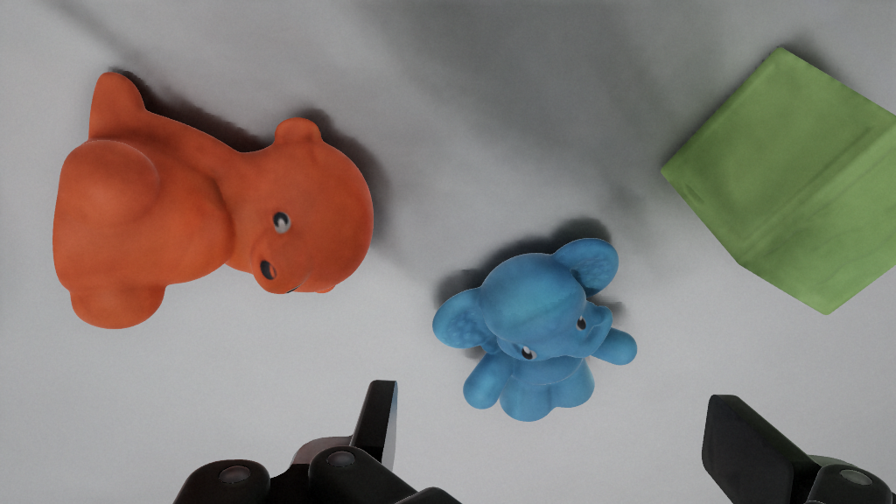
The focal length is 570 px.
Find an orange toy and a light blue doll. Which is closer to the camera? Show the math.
Orange toy: pixel (277, 202), depth ≈ 15.7 cm
Light blue doll: pixel (548, 365), depth ≈ 23.1 cm
Depths: 15.7 < 23.1
Closer to the camera: orange toy
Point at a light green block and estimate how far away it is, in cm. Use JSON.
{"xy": [759, 171], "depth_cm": 17.6}
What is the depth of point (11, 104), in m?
0.16
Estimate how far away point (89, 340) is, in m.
0.22
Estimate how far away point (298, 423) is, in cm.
27.1
